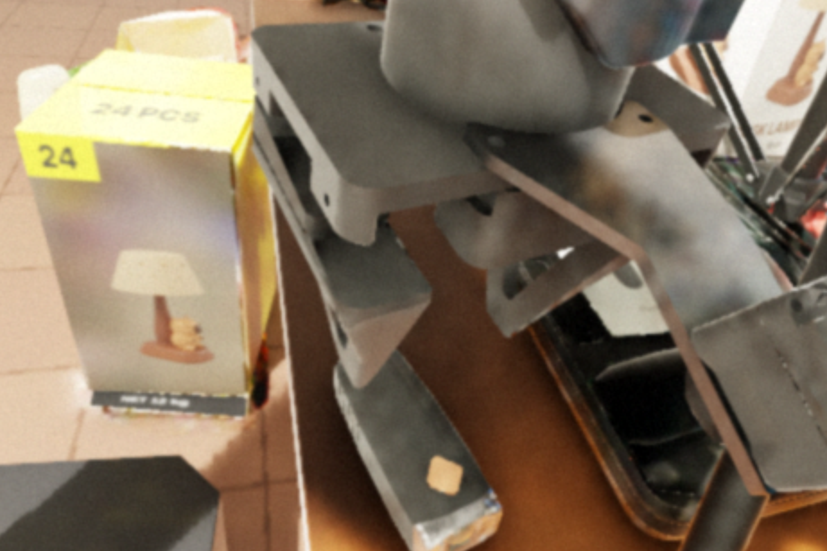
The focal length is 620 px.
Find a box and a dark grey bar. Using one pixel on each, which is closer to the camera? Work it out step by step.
Box: pixel (106, 169), depth ≈ 94.5 cm
Dark grey bar: pixel (411, 456), depth ≈ 21.0 cm
Compare the depths: 21.0 < 94.5
Closer: dark grey bar
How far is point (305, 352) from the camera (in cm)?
27.9
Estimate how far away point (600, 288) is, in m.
0.316
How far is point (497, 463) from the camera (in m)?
0.246
